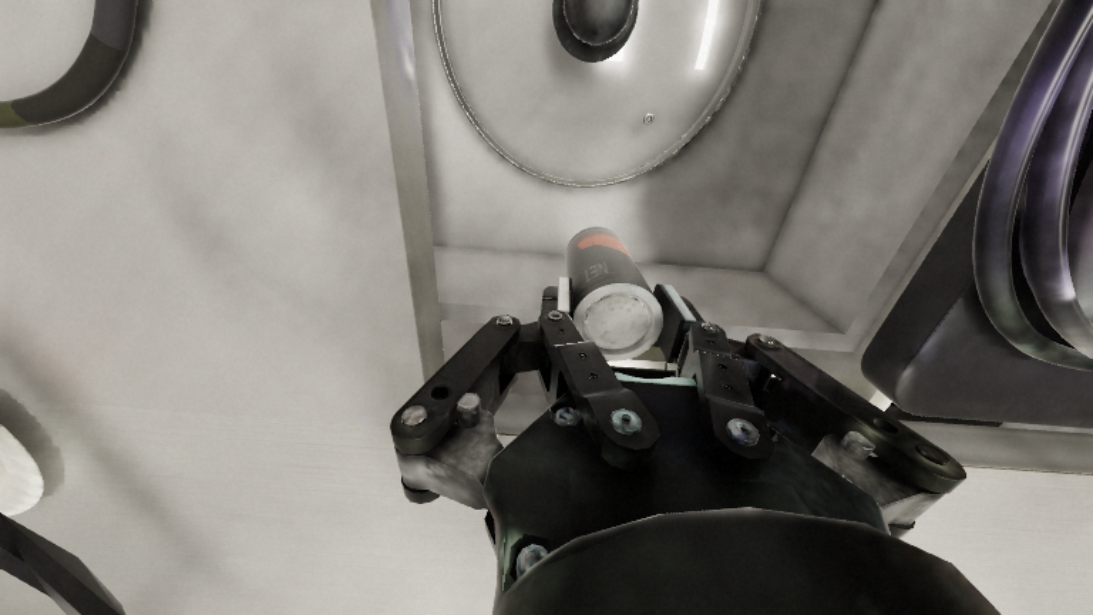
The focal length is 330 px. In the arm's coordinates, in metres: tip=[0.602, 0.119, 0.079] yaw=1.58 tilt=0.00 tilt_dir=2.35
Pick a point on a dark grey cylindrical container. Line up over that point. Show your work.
Dark grey cylindrical container: at (581, 255)
Spot straight below the gripper: (597, 251)
Error right in the picture ≈ -0.015 m
Error up in the picture ≈ 0.012 m
Picture right, in the arm's axes = (cos(yaw), sin(yaw)) = (cos(1.58), sin(1.58)) = (-0.009, 1.000)
Picture up, in the arm's axes = (-sin(yaw), cos(yaw)) = (-1.000, -0.009)
Move = error right × picture right + error up × picture up = -0.015 × (-0.009, 1.000) + 0.012 × (-1.000, -0.009) = (-0.012, -0.015) m
New position = tip + move = (0.602, 0.119) + (-0.012, -0.015) = (0.590, 0.104) m
Distance to move = √((-0.012)² + (-0.015)²) = 0.019 m
Lined up to begin with (within 0.02 m)? 0.019 < 0.02, so yes
